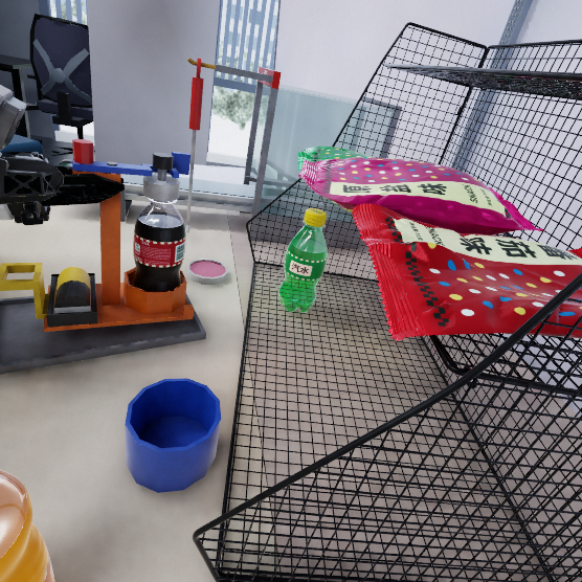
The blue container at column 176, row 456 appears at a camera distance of 297 millimeters.
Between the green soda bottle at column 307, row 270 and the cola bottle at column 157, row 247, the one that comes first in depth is the cola bottle.
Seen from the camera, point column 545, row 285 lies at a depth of 251 millimeters.
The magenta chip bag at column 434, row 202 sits 306 millimeters from the camera.
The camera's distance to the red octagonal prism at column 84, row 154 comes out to 366 millimeters.
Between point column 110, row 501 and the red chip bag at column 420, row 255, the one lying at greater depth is point column 110, row 501.
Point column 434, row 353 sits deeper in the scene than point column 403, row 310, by 347 millimeters.
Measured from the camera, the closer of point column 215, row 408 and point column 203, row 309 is point column 215, row 408.
